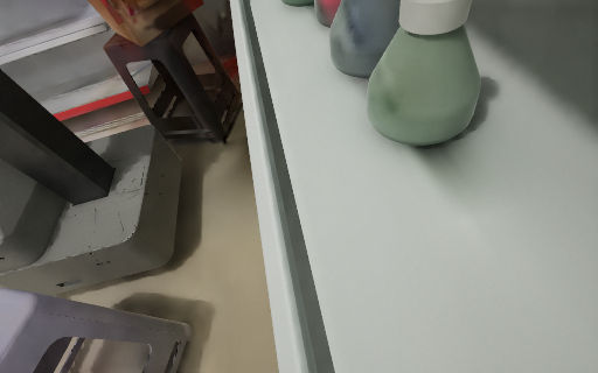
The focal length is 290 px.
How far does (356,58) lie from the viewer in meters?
0.173

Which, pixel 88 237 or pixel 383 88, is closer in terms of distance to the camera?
pixel 383 88

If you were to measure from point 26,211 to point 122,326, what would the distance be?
1.504 feet

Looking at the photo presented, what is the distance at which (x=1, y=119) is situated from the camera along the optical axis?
64.7cm

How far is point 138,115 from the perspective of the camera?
1567 millimetres

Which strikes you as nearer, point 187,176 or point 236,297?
point 236,297

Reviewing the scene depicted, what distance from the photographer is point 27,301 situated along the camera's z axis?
487mm

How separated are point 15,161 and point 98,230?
0.259 metres

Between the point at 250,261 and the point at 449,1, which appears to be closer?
the point at 449,1

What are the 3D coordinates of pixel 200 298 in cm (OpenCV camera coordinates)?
(-31.3, 35.7, 90.9)

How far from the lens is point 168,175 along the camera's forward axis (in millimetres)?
1058

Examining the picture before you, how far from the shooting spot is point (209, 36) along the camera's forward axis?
1.692m

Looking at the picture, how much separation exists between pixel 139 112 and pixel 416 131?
1.795 m

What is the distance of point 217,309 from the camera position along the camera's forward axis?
879mm

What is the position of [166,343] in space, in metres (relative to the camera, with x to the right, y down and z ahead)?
(-0.350, 0.415, 0.757)

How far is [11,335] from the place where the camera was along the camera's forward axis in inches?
18.02

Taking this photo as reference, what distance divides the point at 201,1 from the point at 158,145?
58.0 centimetres
